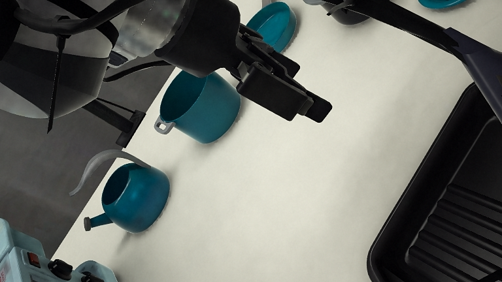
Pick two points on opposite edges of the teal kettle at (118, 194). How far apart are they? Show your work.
True span ≈ 12.3 cm
Edges: (103, 225), (138, 158)
Span in pixels = sqrt((138 - 103)^2 + (225 - 158)^2) = 76 px
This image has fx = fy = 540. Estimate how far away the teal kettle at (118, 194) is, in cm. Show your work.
Distance from the camera = focal length * true span / span in pixels = 540 * 12.3 / 76 = 87.4 cm
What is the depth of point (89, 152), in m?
1.274
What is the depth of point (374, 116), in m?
0.653
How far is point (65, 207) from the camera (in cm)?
129.3
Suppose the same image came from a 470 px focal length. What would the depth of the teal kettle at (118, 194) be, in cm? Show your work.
Distance from the camera = focal length * true span / span in pixels = 470 * 12.3 / 76 = 76.1 cm
